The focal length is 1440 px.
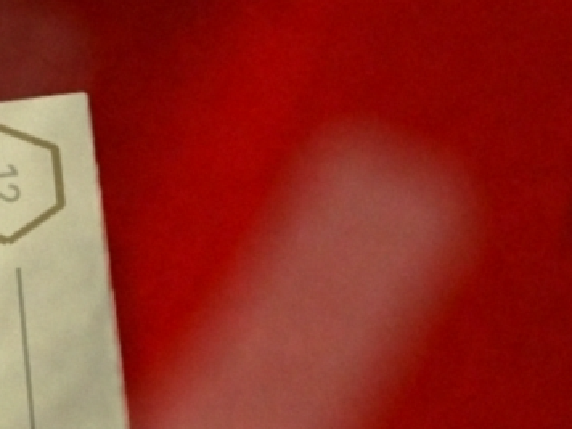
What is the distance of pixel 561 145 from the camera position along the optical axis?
0.213m

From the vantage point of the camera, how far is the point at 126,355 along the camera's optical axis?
194 mm

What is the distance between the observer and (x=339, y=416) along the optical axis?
19.2 cm

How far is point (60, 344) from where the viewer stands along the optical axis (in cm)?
15.7

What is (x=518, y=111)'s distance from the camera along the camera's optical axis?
0.216 meters

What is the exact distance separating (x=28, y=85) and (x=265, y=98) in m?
0.036

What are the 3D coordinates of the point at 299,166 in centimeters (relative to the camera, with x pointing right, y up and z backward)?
(0.2, 0.7, -21.0)

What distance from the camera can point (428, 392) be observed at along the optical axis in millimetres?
194

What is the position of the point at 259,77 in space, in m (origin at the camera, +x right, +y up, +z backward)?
(-0.004, 0.020, -0.217)

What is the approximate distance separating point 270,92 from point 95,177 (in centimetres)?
5.4

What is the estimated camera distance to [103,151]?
209mm

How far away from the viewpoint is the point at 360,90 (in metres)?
0.216

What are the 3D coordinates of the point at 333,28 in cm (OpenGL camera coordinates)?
(0.7, 2.8, -22.1)

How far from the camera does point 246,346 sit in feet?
0.642

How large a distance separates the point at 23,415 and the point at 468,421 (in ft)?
0.216
